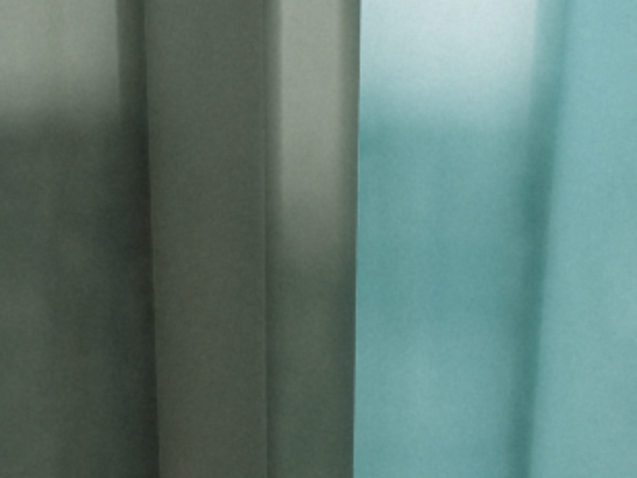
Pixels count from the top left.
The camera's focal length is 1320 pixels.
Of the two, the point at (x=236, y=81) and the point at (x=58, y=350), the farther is the point at (x=58, y=350).
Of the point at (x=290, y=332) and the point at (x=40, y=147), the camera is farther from the point at (x=40, y=147).
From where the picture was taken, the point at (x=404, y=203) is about 192 mm away.
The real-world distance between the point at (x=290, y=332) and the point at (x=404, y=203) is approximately 61 mm.
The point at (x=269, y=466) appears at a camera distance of 141 mm.
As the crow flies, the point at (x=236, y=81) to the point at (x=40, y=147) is 56 mm.
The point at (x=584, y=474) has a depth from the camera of 181 mm.
